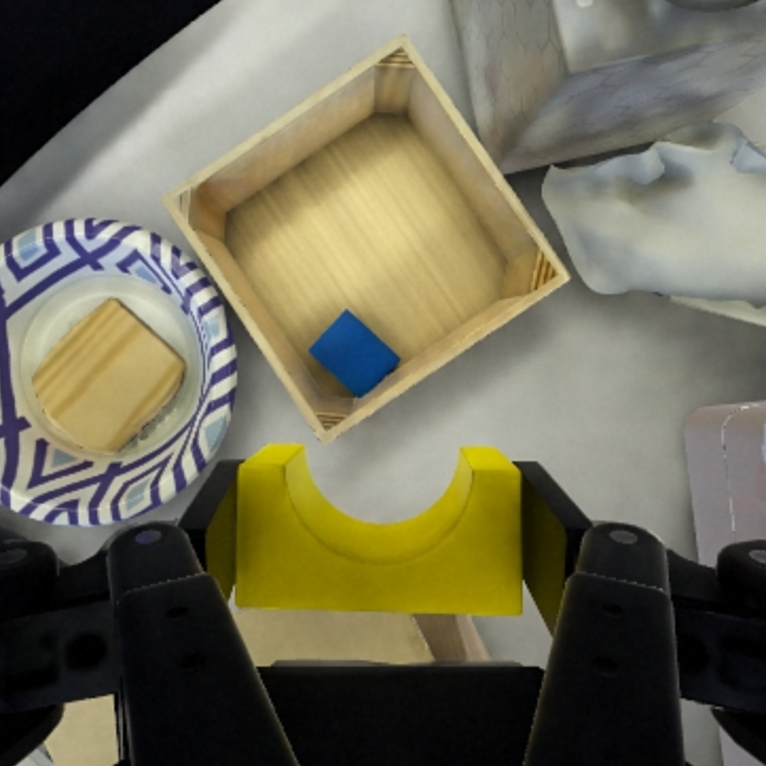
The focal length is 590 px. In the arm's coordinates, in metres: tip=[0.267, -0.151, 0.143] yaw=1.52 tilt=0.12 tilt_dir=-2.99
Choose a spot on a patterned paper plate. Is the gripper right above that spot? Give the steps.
Patterned paper plate: pixel (77, 269)
Spot straight below the gripper: (373, 398)
Error right in the image ~ -0.158 m
Error up in the image ~ 0.070 m
Image right, in the arm's axes = (cos(yaw), sin(yaw)) = (cos(1.52), sin(1.52)) = (0.051, 0.999)
Image up, in the arm's axes = (-sin(yaw), cos(yaw)) = (-0.999, 0.051)
Move = error right * image right + error up * image up = -0.158 * (0.051, 0.999) + 0.070 * (-0.999, 0.051) = (-0.078, -0.154) m
Target = tip + move = (0.267, -0.151) + (-0.078, -0.154) = (0.189, -0.305) m
Distance to move = sqrt((-0.078)**2 + (-0.154)**2) = 0.173 m
Lined up (within 0.02 m)? 0.173 >= 0.02, so no
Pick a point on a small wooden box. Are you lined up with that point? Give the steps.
Small wooden box: pixel (320, 202)
Spot straight below the gripper: (373, 398)
Error right in the image ~ -0.028 m
Error up in the image ~ 0.107 m
Image right, in the arm's axes = (cos(yaw), sin(yaw)) = (cos(1.52), sin(1.52)) = (0.051, 0.999)
Image up, in the arm's axes = (-sin(yaw), cos(yaw)) = (-0.999, 0.051)
Move = error right * image right + error up * image up = -0.028 * (0.051, 0.999) + 0.107 * (-0.999, 0.051) = (-0.108, -0.023) m
Target = tip + move = (0.267, -0.151) + (-0.108, -0.023) = (0.159, -0.174) m
Distance to move = sqrt((-0.108)**2 + (-0.023)**2) = 0.110 m
Lined up (within 0.02 m)? 0.110 >= 0.02, so no
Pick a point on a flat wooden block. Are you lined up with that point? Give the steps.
Flat wooden block: pixel (136, 379)
Spot straight below the gripper: (373, 398)
Error right in the image ~ -0.127 m
Error up in the image ~ 0.012 m
Image right, in the arm's axes = (cos(yaw), sin(yaw)) = (cos(1.52), sin(1.52)) = (0.051, 0.999)
Image up, in the arm's axes = (-sin(yaw), cos(yaw)) = (-0.999, 0.051)
Move = error right * image right + error up * image up = -0.127 * (0.051, 0.999) + 0.012 * (-0.999, 0.051) = (-0.018, -0.126) m
Target = tip + move = (0.267, -0.151) + (-0.018, -0.126) = (0.249, -0.277) m
Distance to move = sqrt((-0.018)**2 + (-0.126)**2) = 0.127 m
Lined up (within 0.02 m)? 0.127 >= 0.02, so no
